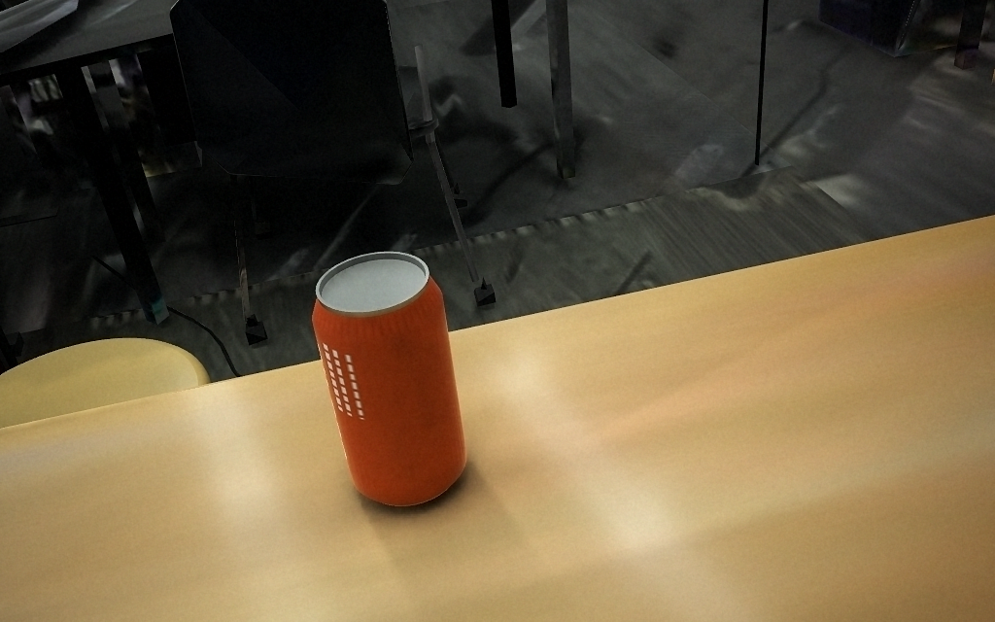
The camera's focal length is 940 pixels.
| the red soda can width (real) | 63 mm. |
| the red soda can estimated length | 133 mm. |
